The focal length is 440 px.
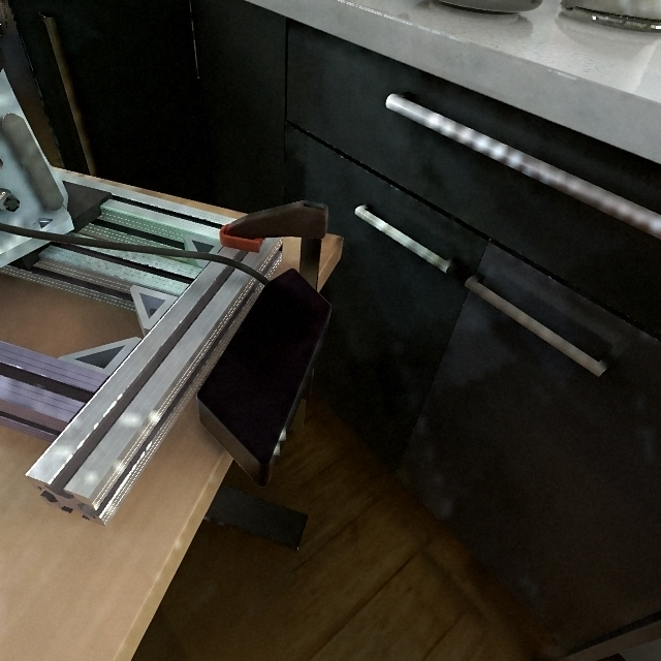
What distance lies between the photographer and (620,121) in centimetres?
36.3

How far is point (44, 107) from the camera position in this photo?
2.463 ft

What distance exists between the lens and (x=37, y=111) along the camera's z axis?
731 millimetres

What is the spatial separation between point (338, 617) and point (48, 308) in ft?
2.66

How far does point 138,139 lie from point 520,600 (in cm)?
111.9

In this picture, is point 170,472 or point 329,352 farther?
point 329,352

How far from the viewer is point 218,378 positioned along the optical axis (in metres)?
0.28

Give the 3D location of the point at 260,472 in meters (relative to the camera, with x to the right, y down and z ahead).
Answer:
(-0.041, 0.083, 0.259)

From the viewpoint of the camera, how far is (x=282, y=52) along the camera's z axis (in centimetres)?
66.6

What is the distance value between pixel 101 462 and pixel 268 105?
680 mm

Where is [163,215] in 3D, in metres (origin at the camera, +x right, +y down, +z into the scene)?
(-0.154, -0.106, 0.410)

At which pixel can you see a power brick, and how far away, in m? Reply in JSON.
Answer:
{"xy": [284, 343], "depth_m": 0.314}

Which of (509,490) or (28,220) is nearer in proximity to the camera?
(28,220)

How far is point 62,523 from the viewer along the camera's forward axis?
0.25 m

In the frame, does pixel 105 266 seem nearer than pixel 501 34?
Yes

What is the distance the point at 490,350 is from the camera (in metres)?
0.60

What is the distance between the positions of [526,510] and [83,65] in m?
1.02

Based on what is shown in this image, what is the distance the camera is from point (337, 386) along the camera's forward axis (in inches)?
38.59
